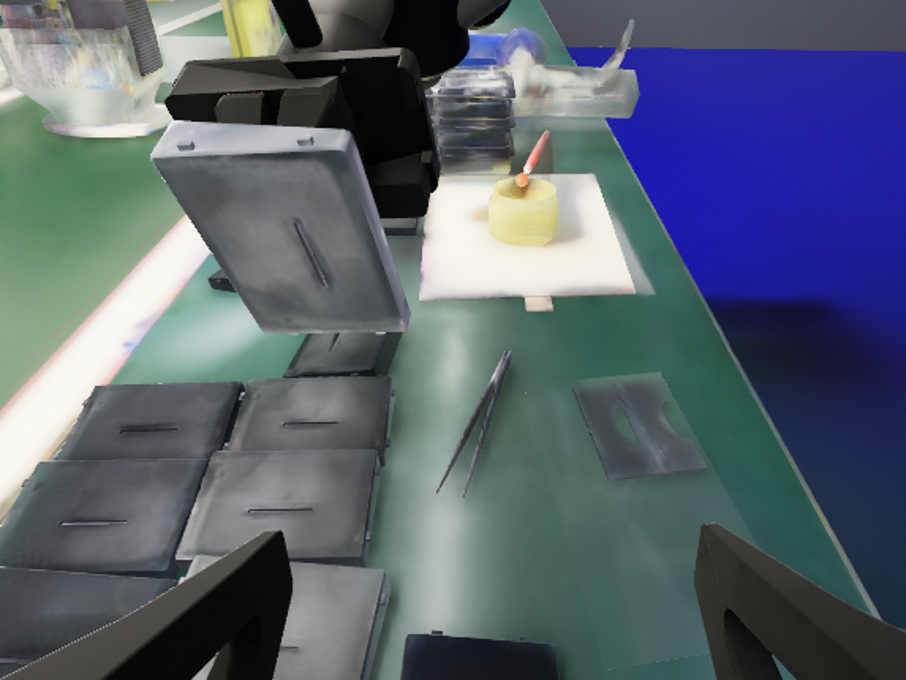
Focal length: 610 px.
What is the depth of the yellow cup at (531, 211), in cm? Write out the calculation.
Actual size ≈ 5.8 cm
Opposite edges: (488, 211), (559, 211)
Size in pixels = 559 − 488 = 71 px
Depth = focal length × actual size / size in pixels = 610 × 5.8 / 71 = 49.8 cm
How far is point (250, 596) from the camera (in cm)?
9.5
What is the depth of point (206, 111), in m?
0.24
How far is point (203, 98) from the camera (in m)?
0.24
